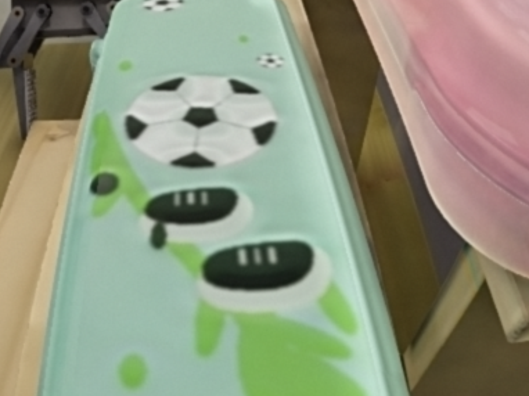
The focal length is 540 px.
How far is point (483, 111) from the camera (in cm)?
6.9
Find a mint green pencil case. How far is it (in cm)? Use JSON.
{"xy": [227, 334], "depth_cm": 9.5}
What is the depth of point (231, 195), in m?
0.12
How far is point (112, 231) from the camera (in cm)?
11.2
